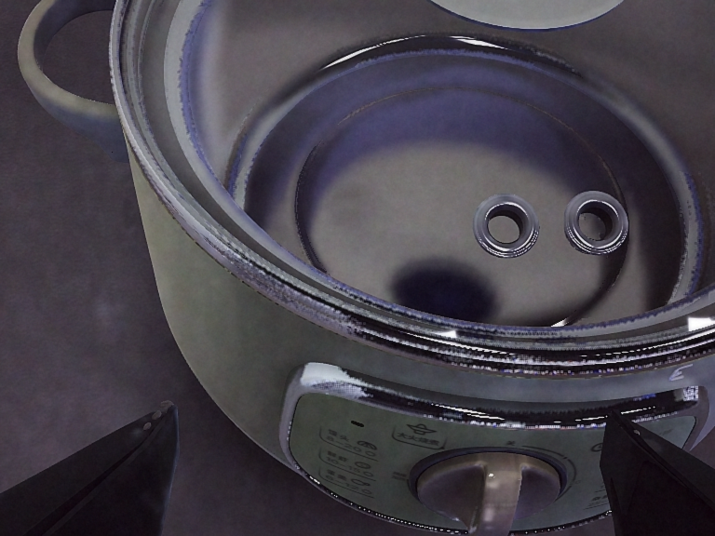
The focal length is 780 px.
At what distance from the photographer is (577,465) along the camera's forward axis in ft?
0.69

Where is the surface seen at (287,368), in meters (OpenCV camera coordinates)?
(-0.019, 0.028, 0.213)

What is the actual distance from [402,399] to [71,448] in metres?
0.17

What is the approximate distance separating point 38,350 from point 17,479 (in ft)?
0.18

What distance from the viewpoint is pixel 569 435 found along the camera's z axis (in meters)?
0.20

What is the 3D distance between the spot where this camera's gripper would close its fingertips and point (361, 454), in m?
0.09

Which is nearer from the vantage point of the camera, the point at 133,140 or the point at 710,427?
the point at 133,140

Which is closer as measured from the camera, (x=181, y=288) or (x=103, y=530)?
(x=103, y=530)

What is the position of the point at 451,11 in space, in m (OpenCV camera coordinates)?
(0.025, -0.068, 0.206)

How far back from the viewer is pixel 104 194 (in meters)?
0.38

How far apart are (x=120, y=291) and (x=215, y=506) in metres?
0.11

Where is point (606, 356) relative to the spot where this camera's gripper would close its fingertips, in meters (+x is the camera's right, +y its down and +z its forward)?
(0.052, -0.009, 0.044)

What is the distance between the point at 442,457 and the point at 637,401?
5.1 centimetres

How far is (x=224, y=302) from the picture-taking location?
8.29 inches

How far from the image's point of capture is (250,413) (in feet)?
0.84

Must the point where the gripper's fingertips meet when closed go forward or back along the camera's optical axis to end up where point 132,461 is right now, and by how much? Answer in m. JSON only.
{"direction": "back", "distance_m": 0.024}

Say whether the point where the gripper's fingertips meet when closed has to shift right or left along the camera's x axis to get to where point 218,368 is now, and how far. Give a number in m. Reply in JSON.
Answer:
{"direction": "left", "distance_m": 0.050}

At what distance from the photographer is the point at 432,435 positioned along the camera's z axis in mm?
199

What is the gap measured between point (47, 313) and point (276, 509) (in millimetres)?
133

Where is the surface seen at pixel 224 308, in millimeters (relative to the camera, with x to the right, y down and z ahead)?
(-36, 11, 213)

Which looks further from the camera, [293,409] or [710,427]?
[710,427]

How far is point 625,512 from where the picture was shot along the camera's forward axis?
121 millimetres

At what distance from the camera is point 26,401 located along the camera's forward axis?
316 millimetres

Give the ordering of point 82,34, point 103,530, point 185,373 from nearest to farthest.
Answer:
point 103,530 < point 185,373 < point 82,34

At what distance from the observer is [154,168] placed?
0.666ft

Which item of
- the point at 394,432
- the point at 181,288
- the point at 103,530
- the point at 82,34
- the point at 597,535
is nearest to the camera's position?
the point at 103,530

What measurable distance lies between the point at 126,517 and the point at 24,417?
22.9 centimetres
